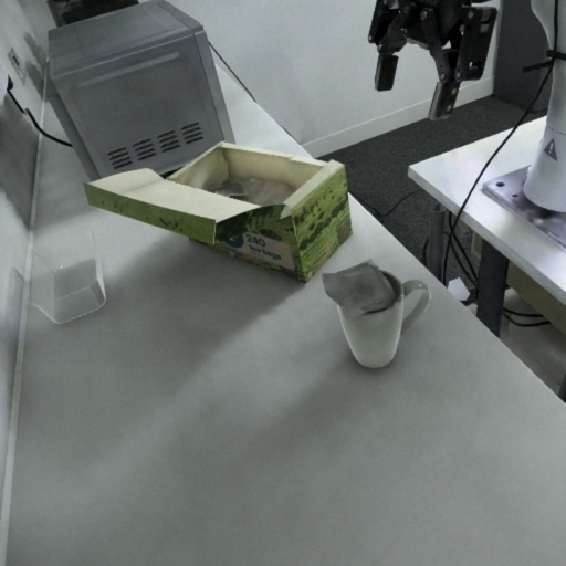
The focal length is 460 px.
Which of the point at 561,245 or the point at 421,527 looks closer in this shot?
the point at 421,527

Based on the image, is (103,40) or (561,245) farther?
(103,40)

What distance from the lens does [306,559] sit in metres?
0.41

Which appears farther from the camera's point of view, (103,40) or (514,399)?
(103,40)

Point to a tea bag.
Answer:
(363, 279)

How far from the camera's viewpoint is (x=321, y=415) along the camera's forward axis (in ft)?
1.67

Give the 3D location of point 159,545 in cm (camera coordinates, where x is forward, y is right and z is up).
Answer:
(44.1, -11.7, -24.9)

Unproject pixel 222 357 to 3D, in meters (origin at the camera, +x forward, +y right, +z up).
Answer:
(0.597, -0.077, -0.096)

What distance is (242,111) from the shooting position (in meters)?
1.19

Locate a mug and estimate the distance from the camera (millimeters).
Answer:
(366,338), 492 millimeters

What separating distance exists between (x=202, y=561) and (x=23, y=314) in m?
0.51

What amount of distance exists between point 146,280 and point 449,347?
1.536ft

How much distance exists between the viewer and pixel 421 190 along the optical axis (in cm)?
233.9

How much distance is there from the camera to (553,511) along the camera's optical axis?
15.77 inches

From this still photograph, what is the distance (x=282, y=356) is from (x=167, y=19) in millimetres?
758

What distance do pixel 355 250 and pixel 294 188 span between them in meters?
0.15

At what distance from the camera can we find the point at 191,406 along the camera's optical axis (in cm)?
55.1

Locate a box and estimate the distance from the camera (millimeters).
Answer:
[314, 219], 631 millimeters

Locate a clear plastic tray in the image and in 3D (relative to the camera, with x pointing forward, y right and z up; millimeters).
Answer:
(74, 293), at (664, -298, -15)

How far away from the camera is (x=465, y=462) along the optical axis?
44.4 centimetres

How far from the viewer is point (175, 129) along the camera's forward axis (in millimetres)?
918
